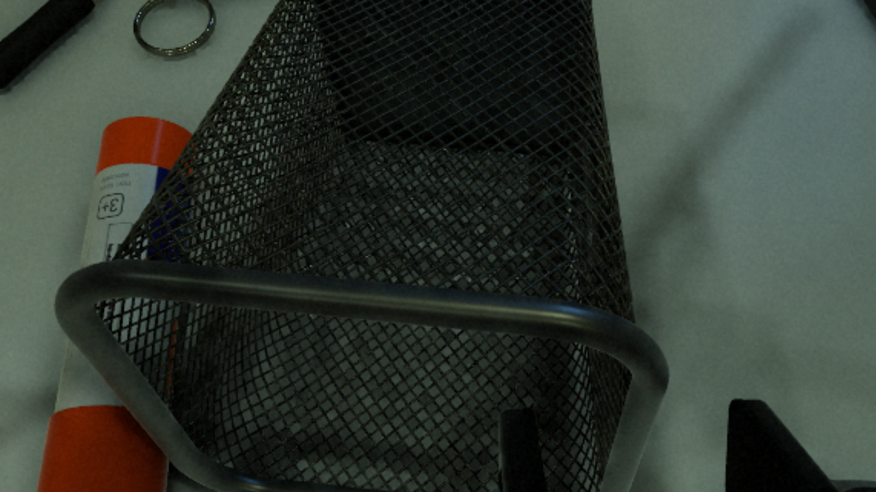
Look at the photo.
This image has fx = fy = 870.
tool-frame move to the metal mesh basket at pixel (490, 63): left 2.4 cm, up 7.0 cm, forward 8.2 cm
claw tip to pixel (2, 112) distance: 21.8 cm
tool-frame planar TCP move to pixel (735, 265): right 4.3 cm, up 1.5 cm
